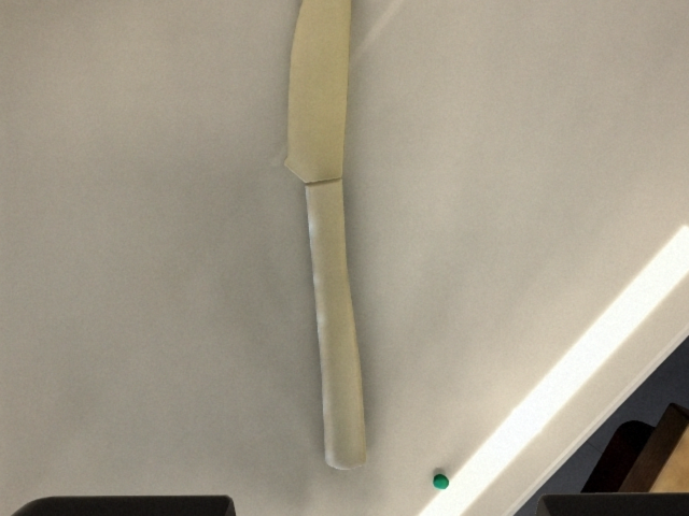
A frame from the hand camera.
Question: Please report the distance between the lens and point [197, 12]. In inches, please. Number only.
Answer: 5.7

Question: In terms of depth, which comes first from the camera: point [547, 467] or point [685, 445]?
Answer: point [547, 467]

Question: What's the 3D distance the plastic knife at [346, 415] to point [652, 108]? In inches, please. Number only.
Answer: 4.5

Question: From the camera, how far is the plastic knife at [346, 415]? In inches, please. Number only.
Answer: 6.3

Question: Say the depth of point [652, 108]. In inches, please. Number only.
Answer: 5.7

